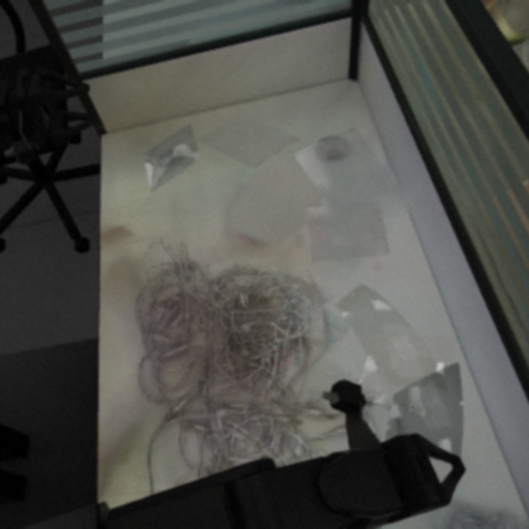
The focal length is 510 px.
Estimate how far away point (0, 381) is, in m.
1.34
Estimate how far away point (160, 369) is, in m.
0.73
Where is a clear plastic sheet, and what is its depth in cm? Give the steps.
Pixel: (426, 353)
Endpoints: (389, 336), (418, 379)
Size in pixels = √((418 − 389)² + (379 − 336)²) = 52 px
True size ≈ 6.3 cm
Distance from the camera = focal length × true size ÷ size in pixels = 510 × 6.3 ÷ 52 = 61.8 cm
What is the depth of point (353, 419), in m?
0.53
